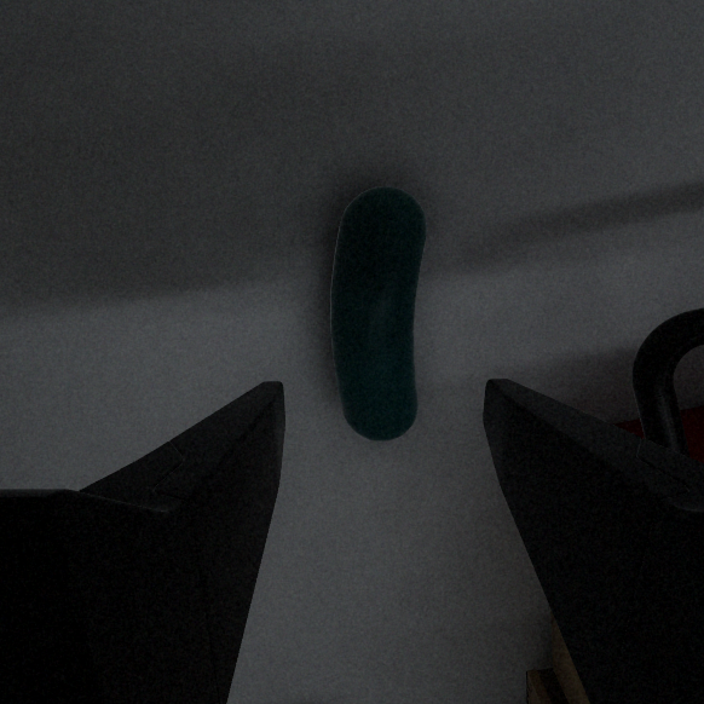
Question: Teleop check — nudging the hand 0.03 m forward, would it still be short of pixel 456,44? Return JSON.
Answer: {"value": true}

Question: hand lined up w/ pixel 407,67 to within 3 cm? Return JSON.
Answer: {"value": false}

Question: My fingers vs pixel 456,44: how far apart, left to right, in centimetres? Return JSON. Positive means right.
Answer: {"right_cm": 2.0}

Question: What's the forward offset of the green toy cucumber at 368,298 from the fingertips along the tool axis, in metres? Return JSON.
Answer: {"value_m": 0.030}

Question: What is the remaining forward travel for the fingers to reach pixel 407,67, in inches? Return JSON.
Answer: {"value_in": 2.2}

